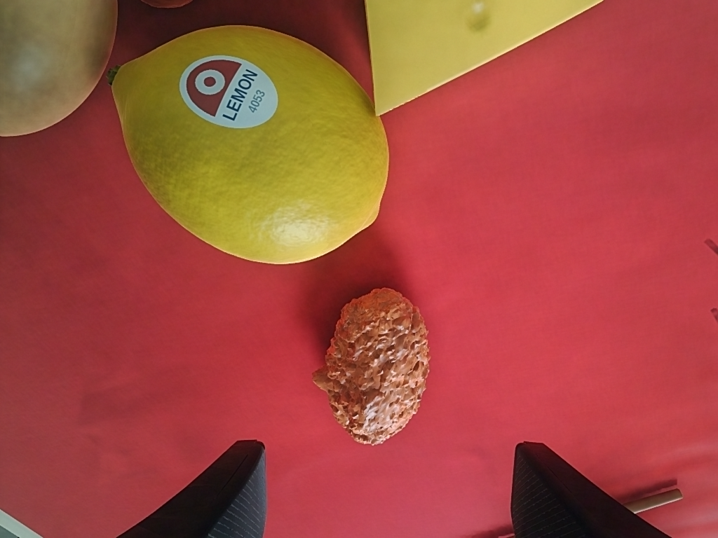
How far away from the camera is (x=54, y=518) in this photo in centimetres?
28.1

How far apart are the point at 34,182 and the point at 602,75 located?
17.4 centimetres

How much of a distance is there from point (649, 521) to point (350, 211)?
26.5cm

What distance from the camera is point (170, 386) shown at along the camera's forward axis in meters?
0.216

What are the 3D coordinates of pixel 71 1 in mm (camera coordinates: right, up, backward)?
(-58, 54, -104)

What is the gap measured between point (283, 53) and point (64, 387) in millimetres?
181

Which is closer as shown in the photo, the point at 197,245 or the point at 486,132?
the point at 486,132

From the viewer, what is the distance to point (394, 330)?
0.166 m

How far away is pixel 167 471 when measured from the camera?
254mm

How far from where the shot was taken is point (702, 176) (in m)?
0.158

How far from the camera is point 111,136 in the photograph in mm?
155

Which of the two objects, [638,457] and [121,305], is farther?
[638,457]

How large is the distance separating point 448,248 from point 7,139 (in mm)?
142

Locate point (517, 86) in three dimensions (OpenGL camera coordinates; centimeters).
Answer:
(4.4, 5.1, -14.4)

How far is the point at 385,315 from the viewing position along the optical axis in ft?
0.539

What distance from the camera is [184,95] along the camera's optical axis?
103mm

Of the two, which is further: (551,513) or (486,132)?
(486,132)
